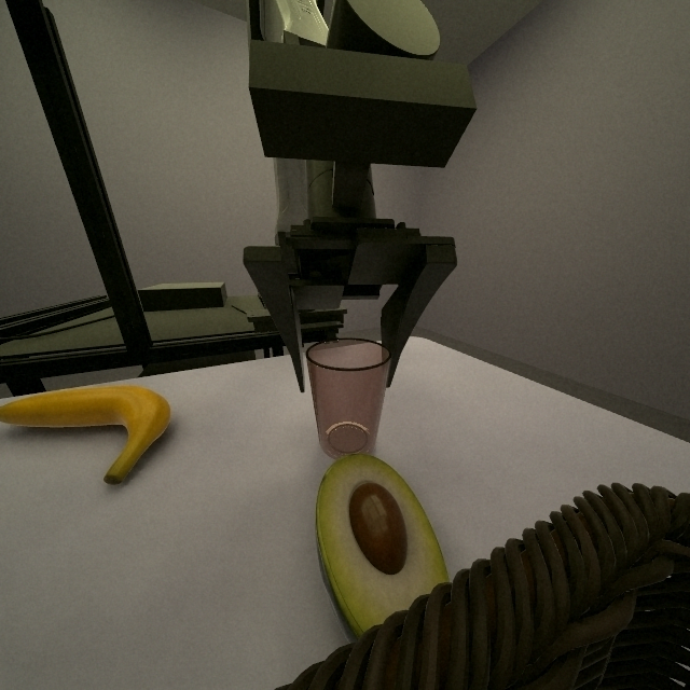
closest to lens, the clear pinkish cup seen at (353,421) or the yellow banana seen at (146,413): clear pinkish cup
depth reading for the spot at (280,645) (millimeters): 101
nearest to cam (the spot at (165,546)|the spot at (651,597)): spot at (651,597)
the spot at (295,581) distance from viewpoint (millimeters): 122
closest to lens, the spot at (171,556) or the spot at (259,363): spot at (171,556)
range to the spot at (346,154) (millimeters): 108
